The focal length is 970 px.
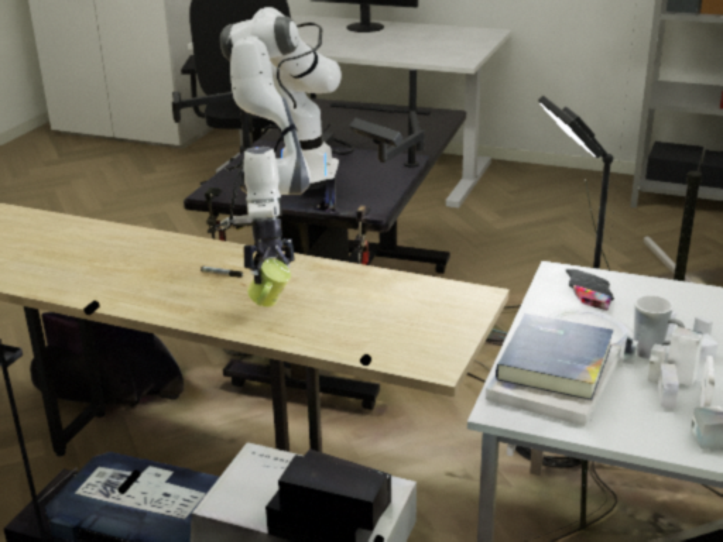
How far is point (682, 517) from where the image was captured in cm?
283.4

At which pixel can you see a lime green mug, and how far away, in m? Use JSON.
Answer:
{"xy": [274, 275], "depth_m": 2.477}

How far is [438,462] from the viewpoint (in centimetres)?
307.9

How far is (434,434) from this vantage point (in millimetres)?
3209

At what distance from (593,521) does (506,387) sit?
0.905m

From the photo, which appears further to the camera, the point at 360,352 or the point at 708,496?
the point at 708,496

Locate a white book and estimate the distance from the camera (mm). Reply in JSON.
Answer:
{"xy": [569, 411], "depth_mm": 2054}

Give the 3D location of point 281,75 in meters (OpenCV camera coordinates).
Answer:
(-0.241, -0.590, 2.918)

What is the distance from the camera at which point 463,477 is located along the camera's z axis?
3010mm

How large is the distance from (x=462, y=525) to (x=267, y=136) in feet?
5.406

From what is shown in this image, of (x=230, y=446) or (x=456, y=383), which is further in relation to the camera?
(x=230, y=446)

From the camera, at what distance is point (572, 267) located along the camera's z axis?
2696 mm

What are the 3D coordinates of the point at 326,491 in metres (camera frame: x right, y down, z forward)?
(-0.068, 0.437, 1.913)

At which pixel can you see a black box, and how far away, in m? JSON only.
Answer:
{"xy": [342, 496], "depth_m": 1.903}

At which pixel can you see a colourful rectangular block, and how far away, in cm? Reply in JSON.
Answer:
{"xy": [593, 297], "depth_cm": 249.4}

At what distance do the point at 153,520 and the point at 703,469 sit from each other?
3.904 feet

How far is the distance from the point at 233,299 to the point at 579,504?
47.38 inches

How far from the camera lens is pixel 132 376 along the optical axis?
130.39 inches

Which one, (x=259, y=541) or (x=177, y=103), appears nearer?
(x=259, y=541)

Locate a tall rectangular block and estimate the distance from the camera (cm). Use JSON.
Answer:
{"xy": [688, 363], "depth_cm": 215.3}

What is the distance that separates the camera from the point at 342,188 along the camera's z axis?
314.7cm

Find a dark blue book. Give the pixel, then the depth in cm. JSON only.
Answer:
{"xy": [534, 357], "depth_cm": 215.5}

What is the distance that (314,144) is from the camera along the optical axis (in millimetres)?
3010
